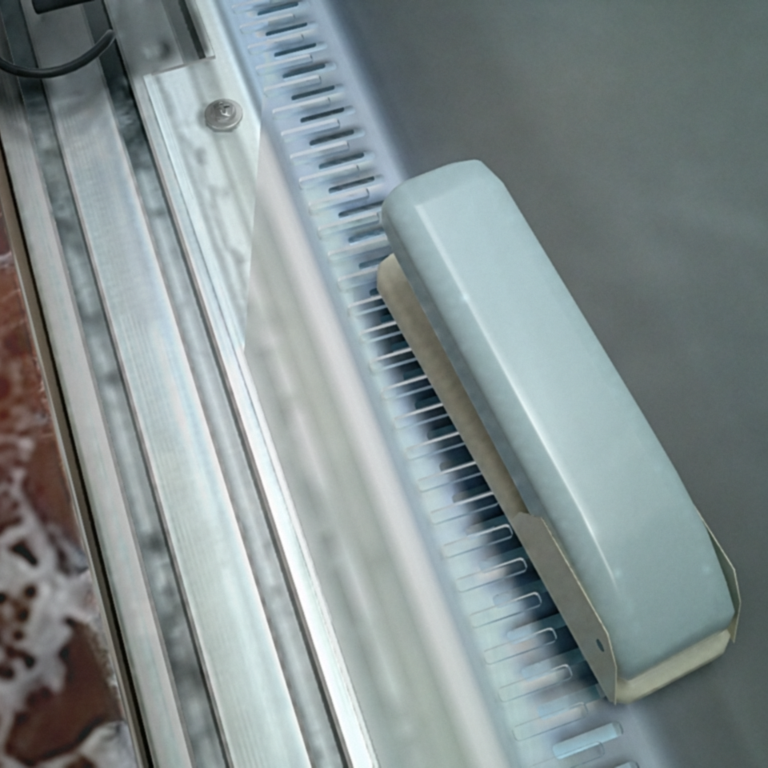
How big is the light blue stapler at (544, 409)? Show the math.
True span ≈ 15.6 cm
Edges: (413, 177), (692, 671)
Span in pixels = √((692 − 413)² + (671 − 177)²) = 567 px
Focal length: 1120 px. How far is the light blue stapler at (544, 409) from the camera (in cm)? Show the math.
Depth = focal length × true span / span in pixels = 1120 × 15.6 / 567 = 30.8 cm
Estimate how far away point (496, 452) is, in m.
0.33
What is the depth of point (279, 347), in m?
0.36
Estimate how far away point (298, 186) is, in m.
0.39
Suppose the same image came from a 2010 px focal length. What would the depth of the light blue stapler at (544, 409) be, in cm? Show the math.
Depth = focal length × true span / span in pixels = 2010 × 15.6 / 567 = 55.3 cm
